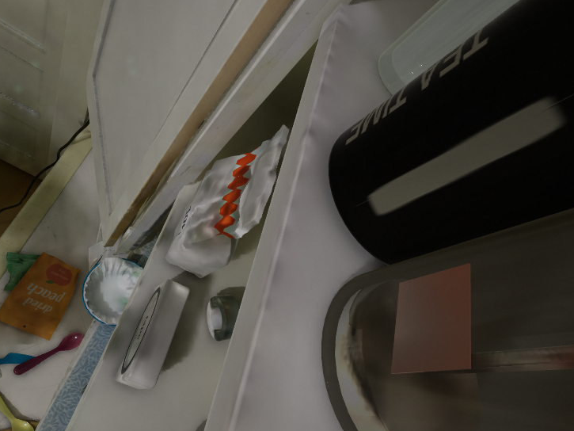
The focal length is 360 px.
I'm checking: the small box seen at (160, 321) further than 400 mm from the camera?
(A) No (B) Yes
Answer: (A) No
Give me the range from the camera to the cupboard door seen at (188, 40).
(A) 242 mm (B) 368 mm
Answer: (B) 368 mm
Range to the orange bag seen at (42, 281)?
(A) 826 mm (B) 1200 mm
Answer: (A) 826 mm
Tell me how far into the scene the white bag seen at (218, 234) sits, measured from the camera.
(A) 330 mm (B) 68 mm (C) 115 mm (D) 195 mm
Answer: (A) 330 mm
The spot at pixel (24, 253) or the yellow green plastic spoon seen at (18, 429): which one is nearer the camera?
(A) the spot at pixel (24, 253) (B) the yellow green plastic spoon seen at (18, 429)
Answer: (B) the yellow green plastic spoon seen at (18, 429)
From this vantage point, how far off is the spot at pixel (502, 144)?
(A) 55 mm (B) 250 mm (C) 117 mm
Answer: (C) 117 mm
